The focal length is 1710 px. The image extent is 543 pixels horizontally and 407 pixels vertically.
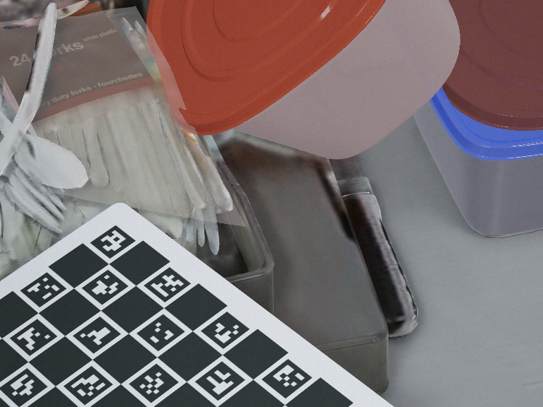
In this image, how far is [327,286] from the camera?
867mm

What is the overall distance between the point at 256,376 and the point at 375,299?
0.150 meters

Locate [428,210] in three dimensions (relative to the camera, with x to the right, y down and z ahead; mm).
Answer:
(89, 4, 969)

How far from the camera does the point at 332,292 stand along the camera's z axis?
864mm

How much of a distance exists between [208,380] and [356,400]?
6.4cm

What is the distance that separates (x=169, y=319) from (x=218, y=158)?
165 millimetres

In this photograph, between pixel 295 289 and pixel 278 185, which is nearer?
pixel 295 289

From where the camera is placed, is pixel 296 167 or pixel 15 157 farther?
pixel 296 167

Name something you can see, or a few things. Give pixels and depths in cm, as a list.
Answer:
- white plastic utensil (47,26): 91.3 cm
- white plastic spoon (38,157): 84.9 cm

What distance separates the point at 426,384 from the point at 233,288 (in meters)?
0.158

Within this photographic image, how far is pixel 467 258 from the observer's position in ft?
3.085

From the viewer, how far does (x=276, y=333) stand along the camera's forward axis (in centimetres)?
73.9

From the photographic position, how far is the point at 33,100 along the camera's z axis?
874 millimetres

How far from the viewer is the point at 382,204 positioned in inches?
38.34

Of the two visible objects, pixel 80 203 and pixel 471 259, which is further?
pixel 471 259

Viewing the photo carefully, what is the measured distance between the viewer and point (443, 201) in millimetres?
975

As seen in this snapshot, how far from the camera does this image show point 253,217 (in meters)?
0.841

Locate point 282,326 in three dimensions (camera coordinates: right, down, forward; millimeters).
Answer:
(5, 53, 742)
